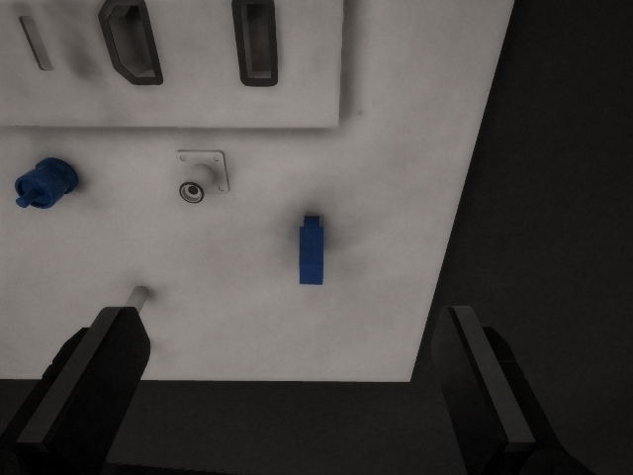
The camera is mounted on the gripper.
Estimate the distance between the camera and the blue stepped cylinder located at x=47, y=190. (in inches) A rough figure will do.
5 in
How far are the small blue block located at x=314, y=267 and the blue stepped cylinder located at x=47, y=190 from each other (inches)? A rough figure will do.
4 in
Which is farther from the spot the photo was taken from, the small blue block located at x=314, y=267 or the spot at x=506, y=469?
the small blue block located at x=314, y=267
